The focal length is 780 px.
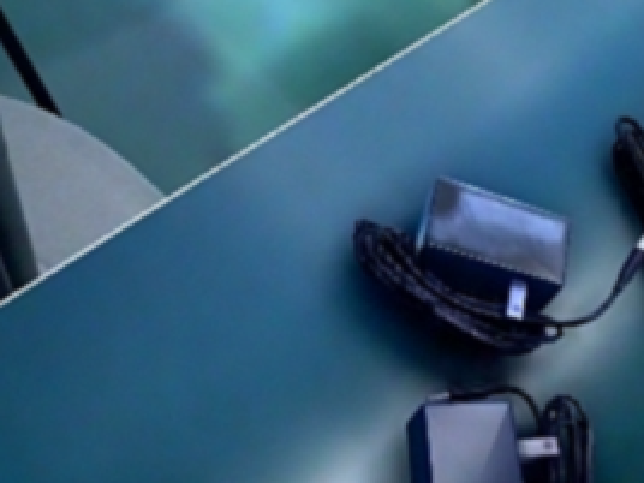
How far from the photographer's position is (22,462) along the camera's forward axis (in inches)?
10.27

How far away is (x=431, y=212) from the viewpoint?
0.964ft

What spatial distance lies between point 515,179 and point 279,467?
0.520ft

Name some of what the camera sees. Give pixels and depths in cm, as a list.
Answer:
- power adapter (479, 436): 25.4 cm

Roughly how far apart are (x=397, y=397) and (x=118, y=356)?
0.09 meters

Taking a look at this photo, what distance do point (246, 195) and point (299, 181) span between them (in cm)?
2.1

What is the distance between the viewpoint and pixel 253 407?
276 millimetres

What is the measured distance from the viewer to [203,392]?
0.28 metres

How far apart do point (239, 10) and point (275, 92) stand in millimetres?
161

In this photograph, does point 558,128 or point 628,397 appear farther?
point 558,128

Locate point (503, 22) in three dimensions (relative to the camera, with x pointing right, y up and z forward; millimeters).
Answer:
(89, 106, 381)

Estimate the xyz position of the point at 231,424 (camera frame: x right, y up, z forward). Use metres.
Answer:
(-0.028, -0.062, 0.273)

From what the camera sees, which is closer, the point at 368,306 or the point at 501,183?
the point at 368,306

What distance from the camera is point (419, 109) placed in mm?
348

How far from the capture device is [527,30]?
381 mm

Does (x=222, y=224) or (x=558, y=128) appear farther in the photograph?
(x=558, y=128)

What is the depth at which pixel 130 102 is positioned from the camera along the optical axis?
1.23 m

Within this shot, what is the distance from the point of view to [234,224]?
0.31 metres
